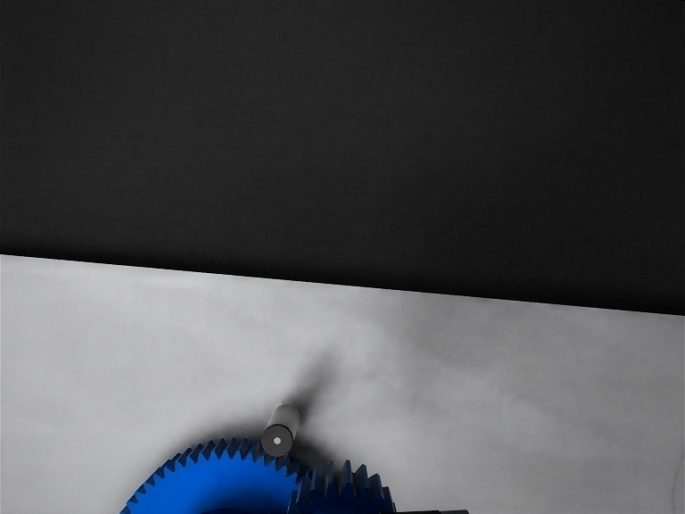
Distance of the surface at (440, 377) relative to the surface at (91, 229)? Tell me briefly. ~11 cm
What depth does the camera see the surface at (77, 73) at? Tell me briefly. About 14 cm.
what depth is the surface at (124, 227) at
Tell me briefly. 14 cm, roughly.
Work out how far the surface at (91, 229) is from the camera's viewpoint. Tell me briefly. 14 cm, roughly.
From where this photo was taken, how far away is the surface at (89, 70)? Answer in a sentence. The surface at (89, 70) sits about 14 cm away.
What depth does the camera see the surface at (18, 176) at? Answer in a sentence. That's 14 cm.
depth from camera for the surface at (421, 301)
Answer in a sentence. The depth is 13 cm.
